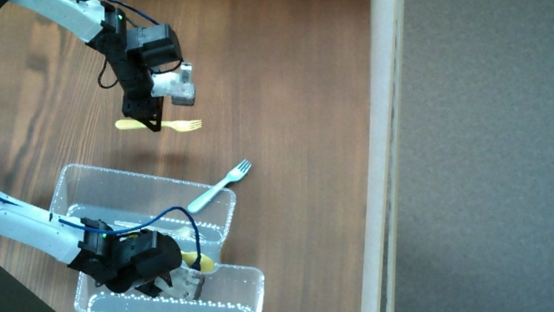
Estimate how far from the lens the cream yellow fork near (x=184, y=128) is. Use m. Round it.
approx. 4.4 metres

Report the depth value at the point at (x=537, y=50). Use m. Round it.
approx. 5.7 metres

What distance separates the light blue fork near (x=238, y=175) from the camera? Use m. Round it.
approx. 4.4 metres

